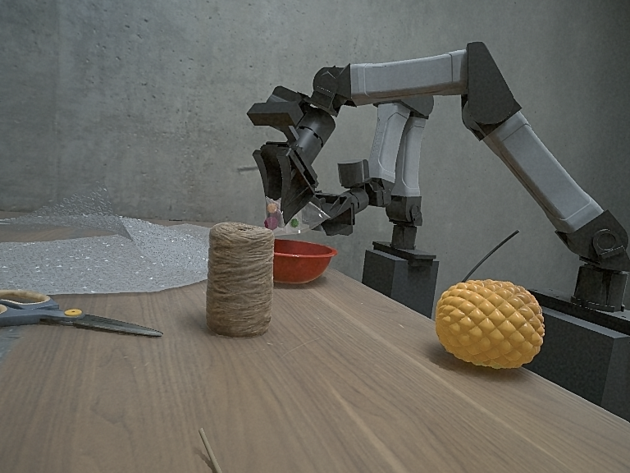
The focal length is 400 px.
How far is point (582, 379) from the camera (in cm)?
58.1
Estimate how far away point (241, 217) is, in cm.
140.2
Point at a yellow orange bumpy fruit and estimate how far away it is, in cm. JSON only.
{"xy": [467, 328], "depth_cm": 37.2}
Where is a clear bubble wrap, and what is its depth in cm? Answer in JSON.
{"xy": [75, 261], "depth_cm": 62.5}
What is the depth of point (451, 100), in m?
1.715
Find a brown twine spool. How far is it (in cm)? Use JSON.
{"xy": [235, 273], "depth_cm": 39.3}
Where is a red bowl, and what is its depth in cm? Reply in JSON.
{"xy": [308, 256], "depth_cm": 60.5}
